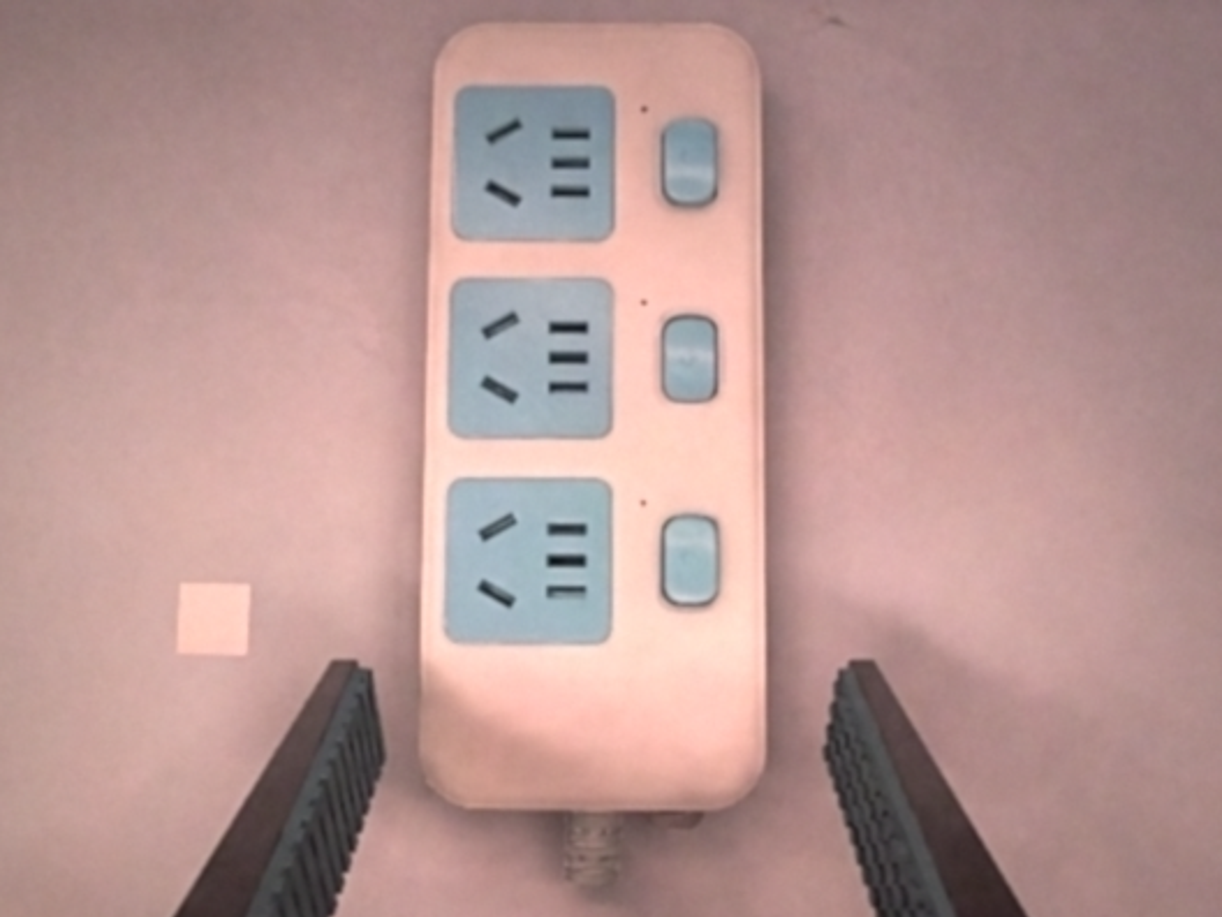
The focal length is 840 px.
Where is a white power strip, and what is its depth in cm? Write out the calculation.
Location: (577, 128)
Edge pixels: (592, 23), (592, 886)
Span in the image = 886 - 23 = 863 px
Actual span ≈ 18.1 cm
Depth = focal length × actual span / span in the image = 840 × 18.1 / 863 = 17.6 cm
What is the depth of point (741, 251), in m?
0.17
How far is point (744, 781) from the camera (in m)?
0.17
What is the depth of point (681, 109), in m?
0.18
